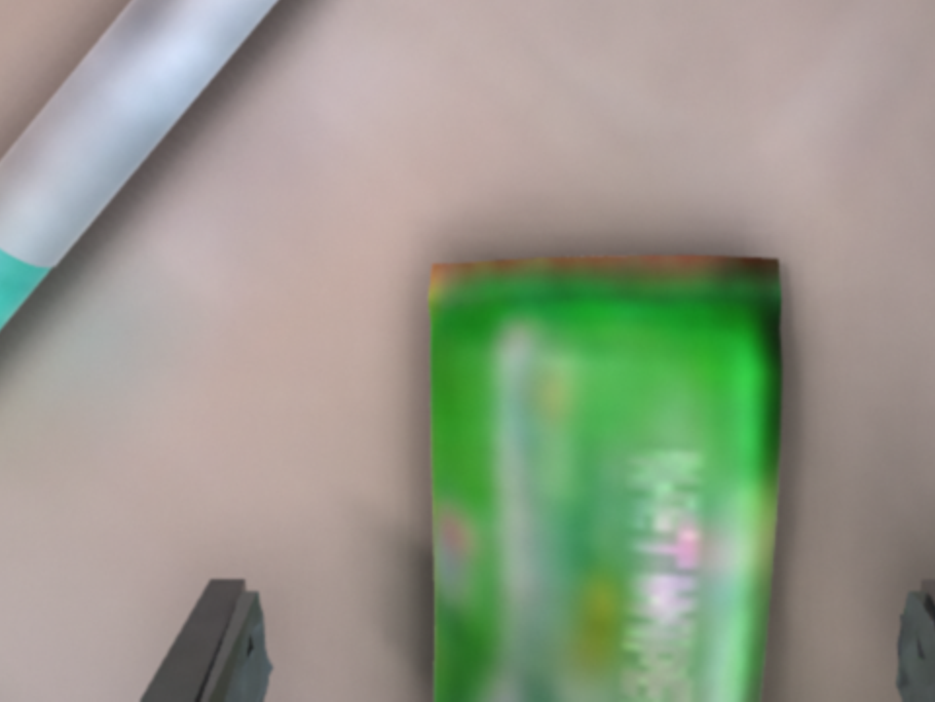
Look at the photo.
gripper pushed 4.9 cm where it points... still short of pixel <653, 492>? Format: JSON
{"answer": false}

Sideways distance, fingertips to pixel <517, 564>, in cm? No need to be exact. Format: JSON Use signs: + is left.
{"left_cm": 1}

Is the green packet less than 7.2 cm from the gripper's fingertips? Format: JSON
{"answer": true}

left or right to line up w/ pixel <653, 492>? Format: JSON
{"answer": "right"}

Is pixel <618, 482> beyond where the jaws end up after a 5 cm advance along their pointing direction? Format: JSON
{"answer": false}

